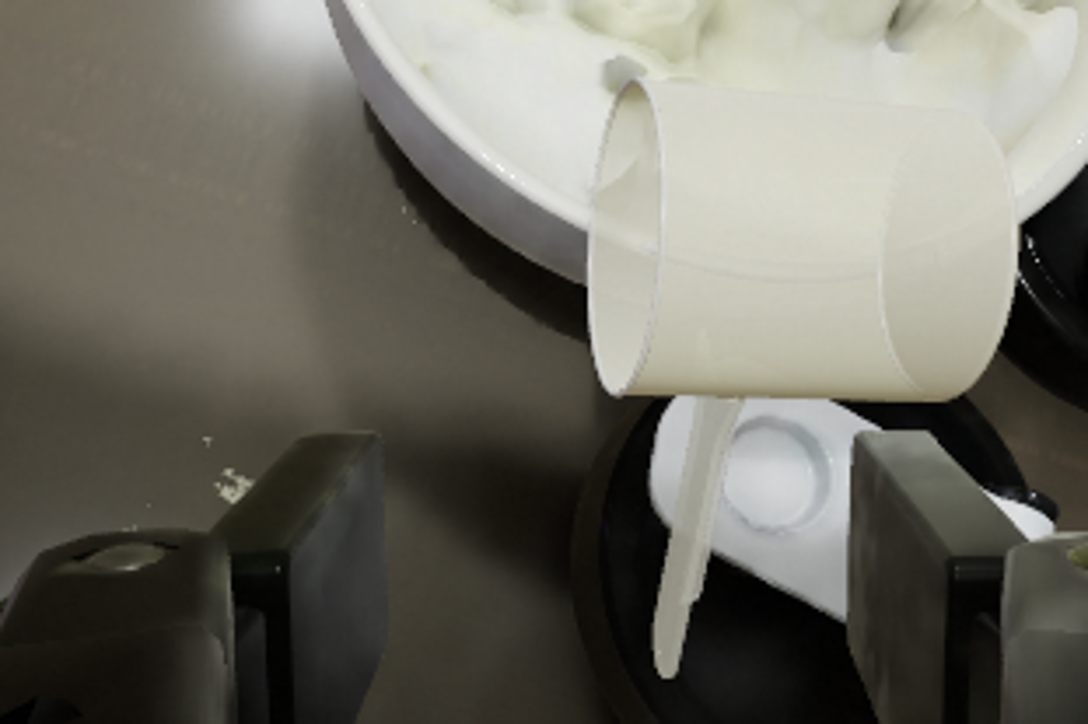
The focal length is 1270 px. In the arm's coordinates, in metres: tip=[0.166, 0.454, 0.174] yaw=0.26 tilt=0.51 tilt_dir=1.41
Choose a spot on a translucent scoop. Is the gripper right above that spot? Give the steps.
Translucent scoop: pixel (736, 285)
Where the gripper would land: (459, 627)
Error right in the image ≈ 0.022 m
Error up in the image ≈ 0.036 m
Image right, in the arm's axes = (cos(yaw), sin(yaw)) = (cos(0.26), sin(0.26)) = (0.966, 0.257)
Image up, in the arm's axes = (-sin(yaw), cos(yaw)) = (-0.257, 0.966)
Move = error right * image right + error up * image up = 0.022 * (0.966, 0.257) + 0.036 * (-0.257, 0.966) = (0.012, 0.040) m
Target = tip + move = (0.166, 0.454) + (0.012, 0.040) = (0.178, 0.494) m
Length of the move = sqrt(0.012^2 + 0.040^2) = 0.042 m
Lined up (within 0.02 m)? 0.042 >= 0.02, so no
